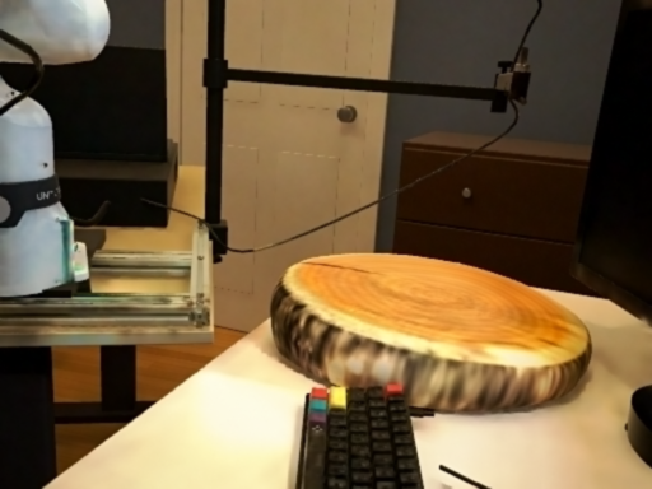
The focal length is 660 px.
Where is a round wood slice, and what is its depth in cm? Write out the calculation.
Position in the image: (473, 339)
Endpoints: (270, 307), (589, 360)
Size in the image = sqrt((589 - 270)**2 + (360 - 307)**2) = 323 px
True size ~ 37.9 cm
Depth = focal length * true size / size in the image = 660 * 37.9 / 323 = 77.4 cm
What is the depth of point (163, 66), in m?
1.323
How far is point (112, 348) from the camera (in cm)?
184.9
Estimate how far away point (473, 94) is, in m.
1.107
